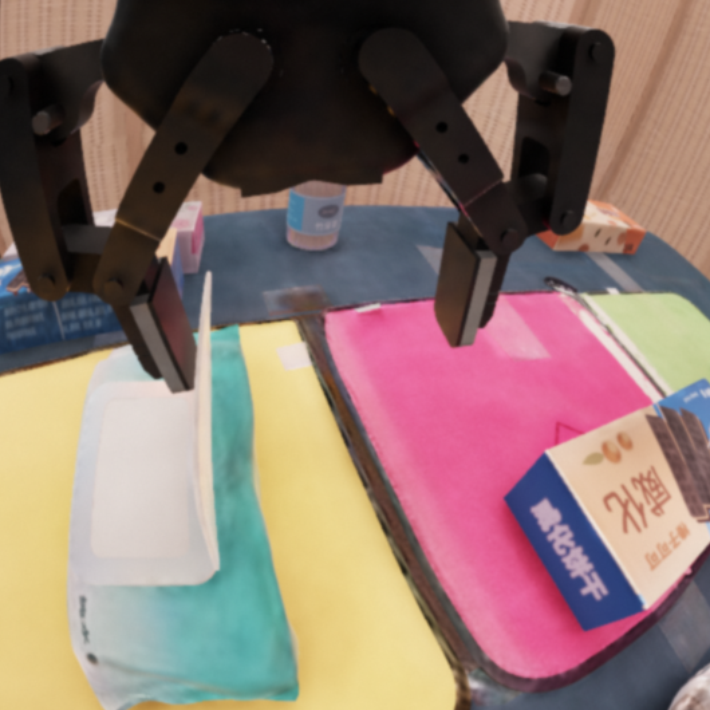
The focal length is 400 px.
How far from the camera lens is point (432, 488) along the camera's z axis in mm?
209

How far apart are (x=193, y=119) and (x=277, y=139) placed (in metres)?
0.018

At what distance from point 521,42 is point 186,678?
0.707 ft

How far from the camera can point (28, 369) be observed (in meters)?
0.225

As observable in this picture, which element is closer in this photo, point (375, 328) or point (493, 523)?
point (493, 523)

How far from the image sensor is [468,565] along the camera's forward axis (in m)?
0.177

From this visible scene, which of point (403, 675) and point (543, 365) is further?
point (543, 365)

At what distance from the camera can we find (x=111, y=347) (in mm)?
250

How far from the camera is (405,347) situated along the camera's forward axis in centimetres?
28.8

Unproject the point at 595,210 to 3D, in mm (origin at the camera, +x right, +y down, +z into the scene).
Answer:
(355, -227, 502)

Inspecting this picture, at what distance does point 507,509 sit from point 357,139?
0.664 feet

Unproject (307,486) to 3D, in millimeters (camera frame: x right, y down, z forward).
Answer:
(-26, 68, 201)

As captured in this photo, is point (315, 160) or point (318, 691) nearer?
point (315, 160)

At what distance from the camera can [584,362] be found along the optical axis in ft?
1.010

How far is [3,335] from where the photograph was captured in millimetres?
224

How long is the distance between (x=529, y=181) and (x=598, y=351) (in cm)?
28.5

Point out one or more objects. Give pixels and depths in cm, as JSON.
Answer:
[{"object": "teal wet wipes pack", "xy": [225, 624], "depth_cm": 12.1}, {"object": "green cloth", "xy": [694, 357], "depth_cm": 35.4}]

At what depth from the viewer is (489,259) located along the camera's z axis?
0.104 metres
